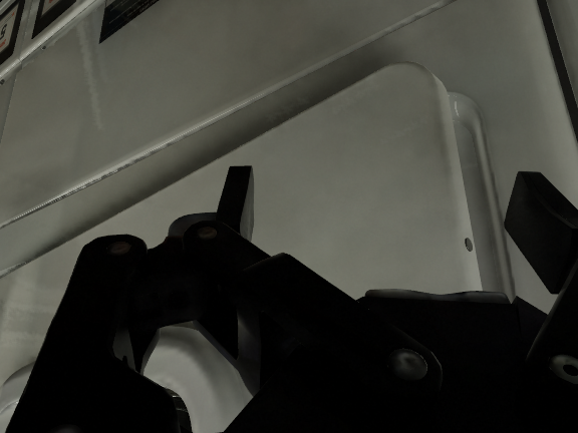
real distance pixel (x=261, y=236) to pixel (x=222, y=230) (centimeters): 16.1
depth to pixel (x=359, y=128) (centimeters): 24.6
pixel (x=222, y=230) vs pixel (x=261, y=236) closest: pixel (x=222, y=230)
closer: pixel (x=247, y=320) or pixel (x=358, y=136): pixel (x=247, y=320)
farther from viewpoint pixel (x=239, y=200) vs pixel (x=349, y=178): pixel (x=349, y=178)
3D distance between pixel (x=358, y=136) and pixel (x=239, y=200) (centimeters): 12.6
